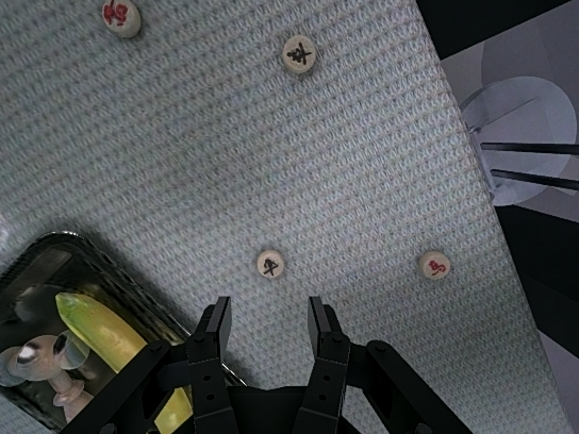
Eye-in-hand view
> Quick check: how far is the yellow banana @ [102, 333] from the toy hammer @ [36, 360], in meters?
0.063 m
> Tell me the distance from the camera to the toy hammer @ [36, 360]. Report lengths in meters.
0.247 m
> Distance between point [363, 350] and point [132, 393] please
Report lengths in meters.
0.099 m
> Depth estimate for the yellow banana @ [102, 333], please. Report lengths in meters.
0.250 m
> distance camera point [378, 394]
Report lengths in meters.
0.134 m
